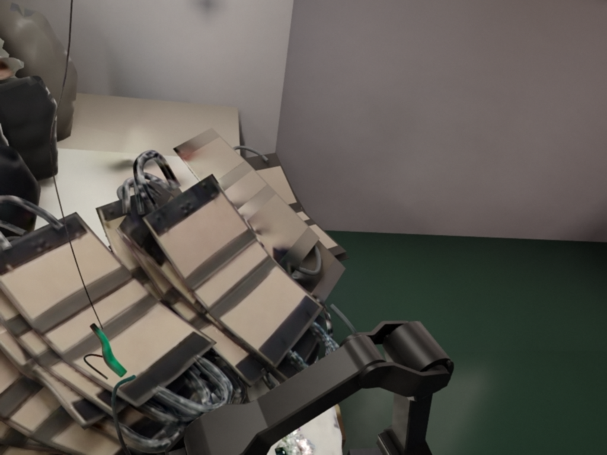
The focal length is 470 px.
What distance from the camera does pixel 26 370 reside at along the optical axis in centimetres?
71.8

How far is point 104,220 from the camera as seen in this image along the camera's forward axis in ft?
2.967

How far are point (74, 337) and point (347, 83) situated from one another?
69.68 inches

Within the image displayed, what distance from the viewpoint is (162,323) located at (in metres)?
0.835

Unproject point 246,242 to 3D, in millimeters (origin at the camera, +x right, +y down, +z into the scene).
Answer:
(-118, 30, 979)

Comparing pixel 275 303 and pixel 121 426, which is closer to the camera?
pixel 121 426

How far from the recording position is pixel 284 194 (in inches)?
54.92

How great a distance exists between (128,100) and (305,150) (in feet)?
2.797

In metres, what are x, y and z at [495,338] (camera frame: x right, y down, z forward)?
(0.882, 0.511, 2.165)

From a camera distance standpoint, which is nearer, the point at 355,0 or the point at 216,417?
the point at 216,417

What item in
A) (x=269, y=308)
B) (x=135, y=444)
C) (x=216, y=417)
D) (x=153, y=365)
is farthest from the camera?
(x=269, y=308)

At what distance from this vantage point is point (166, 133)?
1.843 m

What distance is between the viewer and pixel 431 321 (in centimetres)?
219.8

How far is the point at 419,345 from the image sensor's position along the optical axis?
1.774 feet

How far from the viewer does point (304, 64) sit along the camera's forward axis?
2.124 m

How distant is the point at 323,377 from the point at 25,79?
48.36 inches

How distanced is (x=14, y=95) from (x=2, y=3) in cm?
42.1

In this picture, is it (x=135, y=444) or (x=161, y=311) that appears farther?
(x=161, y=311)

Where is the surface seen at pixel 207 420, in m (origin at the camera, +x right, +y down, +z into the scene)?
(-0.102, 0.205, 0.499)

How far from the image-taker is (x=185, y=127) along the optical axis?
191.2cm

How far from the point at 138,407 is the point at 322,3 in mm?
1804

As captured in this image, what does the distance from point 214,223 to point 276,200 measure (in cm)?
31.2

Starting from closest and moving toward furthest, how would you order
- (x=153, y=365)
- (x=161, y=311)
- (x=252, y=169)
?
(x=153, y=365) < (x=161, y=311) < (x=252, y=169)
